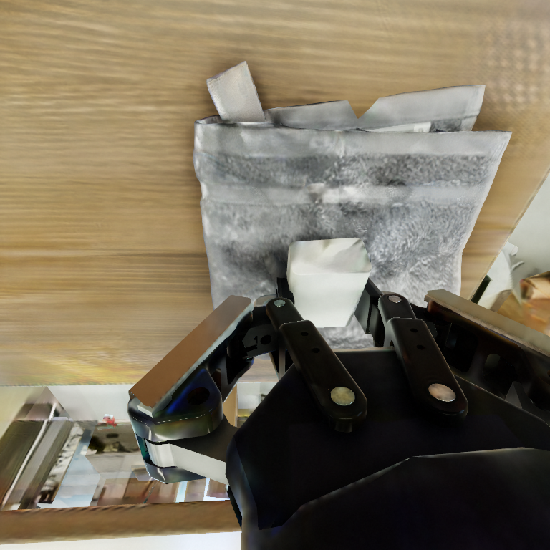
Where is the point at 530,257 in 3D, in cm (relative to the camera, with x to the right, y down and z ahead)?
(101.1, -6.9, 110.7)

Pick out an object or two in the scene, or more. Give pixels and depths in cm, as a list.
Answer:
- white charger [336,280]: 13.0 cm

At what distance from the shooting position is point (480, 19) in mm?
130

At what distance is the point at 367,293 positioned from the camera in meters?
0.136

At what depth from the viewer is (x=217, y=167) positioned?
141mm

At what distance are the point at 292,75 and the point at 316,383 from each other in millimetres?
143

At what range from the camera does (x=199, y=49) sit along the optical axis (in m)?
0.131

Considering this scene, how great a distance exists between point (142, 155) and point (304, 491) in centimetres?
17.1

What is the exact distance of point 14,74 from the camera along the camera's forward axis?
134 mm

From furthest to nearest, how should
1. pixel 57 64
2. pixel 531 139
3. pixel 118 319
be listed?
pixel 118 319, pixel 531 139, pixel 57 64

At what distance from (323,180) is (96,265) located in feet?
0.552

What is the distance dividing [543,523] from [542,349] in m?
0.081

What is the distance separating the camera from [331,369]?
8.0 centimetres

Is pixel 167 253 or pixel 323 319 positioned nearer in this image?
pixel 323 319

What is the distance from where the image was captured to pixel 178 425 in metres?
0.071

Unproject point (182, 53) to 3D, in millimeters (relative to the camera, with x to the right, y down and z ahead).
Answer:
(-44, -105, 132)

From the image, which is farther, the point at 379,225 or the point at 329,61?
the point at 379,225

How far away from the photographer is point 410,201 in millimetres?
158
